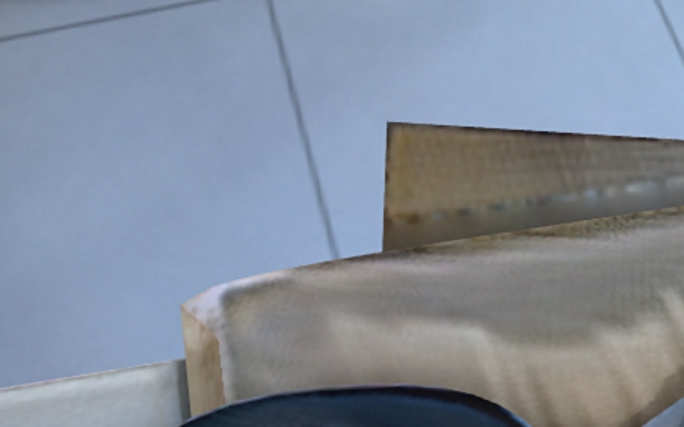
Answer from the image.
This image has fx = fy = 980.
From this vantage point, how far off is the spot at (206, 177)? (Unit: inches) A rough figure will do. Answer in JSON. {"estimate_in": 37}
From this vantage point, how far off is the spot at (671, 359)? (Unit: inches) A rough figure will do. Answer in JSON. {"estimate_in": 5}
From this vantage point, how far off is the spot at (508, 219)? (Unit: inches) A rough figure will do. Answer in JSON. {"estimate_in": 6}
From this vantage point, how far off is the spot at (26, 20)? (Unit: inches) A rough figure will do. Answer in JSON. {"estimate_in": 40}
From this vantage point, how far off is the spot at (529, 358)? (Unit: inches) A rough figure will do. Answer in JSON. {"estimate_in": 5}
